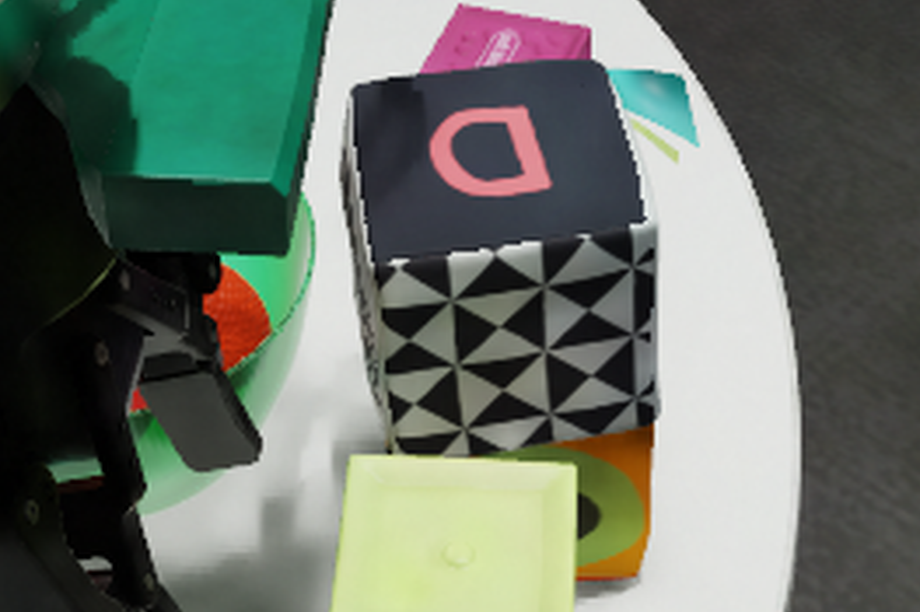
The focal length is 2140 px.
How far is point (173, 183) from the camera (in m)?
0.40
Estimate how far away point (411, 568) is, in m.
0.48
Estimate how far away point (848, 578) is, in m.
1.59
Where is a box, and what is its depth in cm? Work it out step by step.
Position in the image: (463, 337)
Opposite edges: (507, 63), (552, 443)
Apparent size = sqrt((552 - 507)**2 + (443 - 63)**2) = 383 px
True size ~ 11.0 cm
Depth = focal length * true size / apparent size = 2140 * 11.0 / 383 = 61.5 cm
